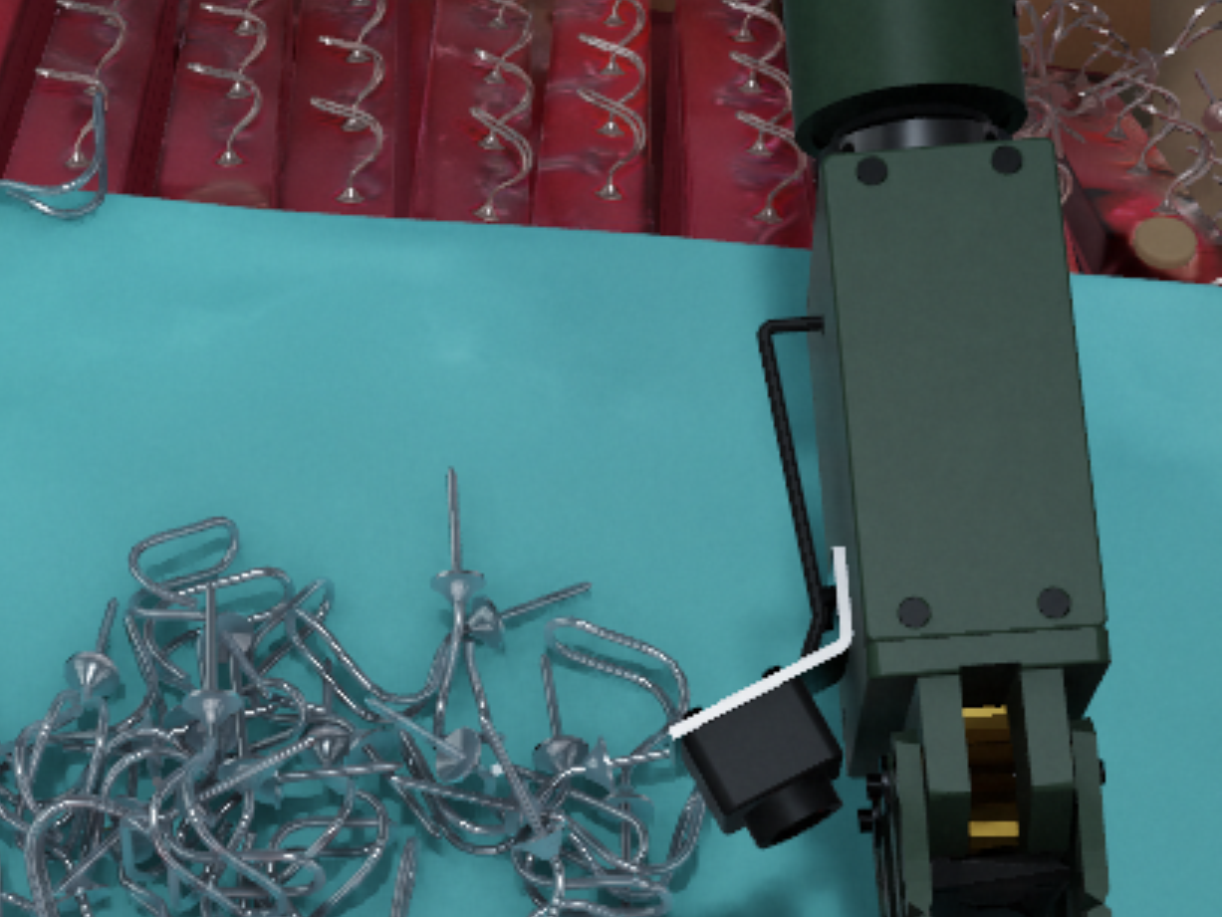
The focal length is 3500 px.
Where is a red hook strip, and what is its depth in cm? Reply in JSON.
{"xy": [339, 126], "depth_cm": 128.0}
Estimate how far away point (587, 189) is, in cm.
119.3
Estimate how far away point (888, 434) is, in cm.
59.2
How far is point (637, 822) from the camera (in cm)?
74.9
